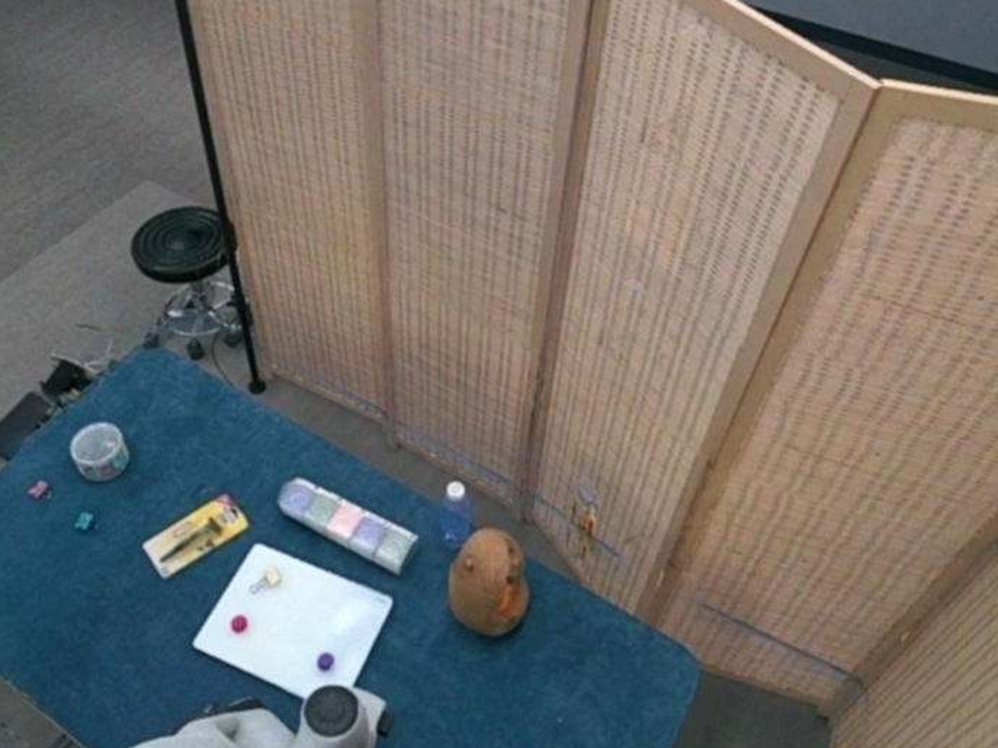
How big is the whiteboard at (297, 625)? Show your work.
Actual span ≈ 30.2 cm
Edge pixels: (223, 591), (368, 658)
Span in pixels = √((368 − 223)² + (658 − 591)²) = 160 px
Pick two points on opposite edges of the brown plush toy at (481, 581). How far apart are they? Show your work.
Actual span ≈ 13.9 cm
Edge pixels: (448, 581), (525, 581)
Span in pixels = 525 − 448 = 77 px
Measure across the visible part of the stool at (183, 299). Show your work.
Actual span ≈ 51.1 cm
Edge pixels: (166, 210), (196, 360)
Span in pixels = √((196 − 166)² + (360 − 210)²) = 153 px
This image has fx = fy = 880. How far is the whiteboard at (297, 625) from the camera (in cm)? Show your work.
Depth = focal length × actual span ÷ span in pixels = 880 × 30.2 ÷ 160 = 166.1 cm
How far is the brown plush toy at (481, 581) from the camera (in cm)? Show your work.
Depth = focal length × actual span ÷ span in pixels = 880 × 13.9 ÷ 77 = 158.9 cm
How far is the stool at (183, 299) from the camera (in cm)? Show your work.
Depth = focal length × actual span ÷ span in pixels = 880 × 51.1 ÷ 153 = 293.9 cm
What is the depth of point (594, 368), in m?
1.901
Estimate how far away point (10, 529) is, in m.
1.728
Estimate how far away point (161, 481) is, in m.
1.804
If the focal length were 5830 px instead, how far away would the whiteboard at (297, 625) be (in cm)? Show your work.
Depth = focal length × actual span ÷ span in pixels = 5830 × 30.2 ÷ 160 = 1100.4 cm
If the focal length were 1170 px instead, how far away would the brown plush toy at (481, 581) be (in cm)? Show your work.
Depth = focal length × actual span ÷ span in pixels = 1170 × 13.9 ÷ 77 = 211.2 cm
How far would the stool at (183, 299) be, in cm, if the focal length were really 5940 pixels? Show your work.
Depth = focal length × actual span ÷ span in pixels = 5940 × 51.1 ÷ 153 = 1983.9 cm
